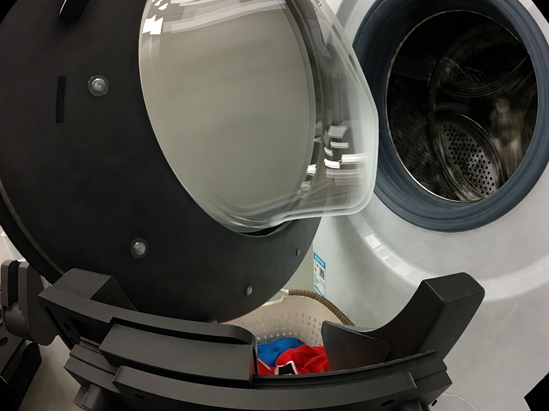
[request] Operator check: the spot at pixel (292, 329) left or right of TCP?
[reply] Right.
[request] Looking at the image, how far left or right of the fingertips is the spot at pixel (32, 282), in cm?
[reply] 33.4 cm left.
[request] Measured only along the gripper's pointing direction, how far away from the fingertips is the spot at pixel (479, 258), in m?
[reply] Around 0.024 m.
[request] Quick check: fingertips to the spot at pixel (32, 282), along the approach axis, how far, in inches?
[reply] Around 0.9 in.
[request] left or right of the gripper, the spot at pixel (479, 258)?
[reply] Right.
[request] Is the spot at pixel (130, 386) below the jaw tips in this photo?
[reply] Yes.
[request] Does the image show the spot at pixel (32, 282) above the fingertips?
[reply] Yes.
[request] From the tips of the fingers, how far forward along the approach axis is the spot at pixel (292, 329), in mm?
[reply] Around 188 mm.
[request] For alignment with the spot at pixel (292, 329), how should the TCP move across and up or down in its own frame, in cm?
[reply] 4.1 cm right / 23.4 cm down.
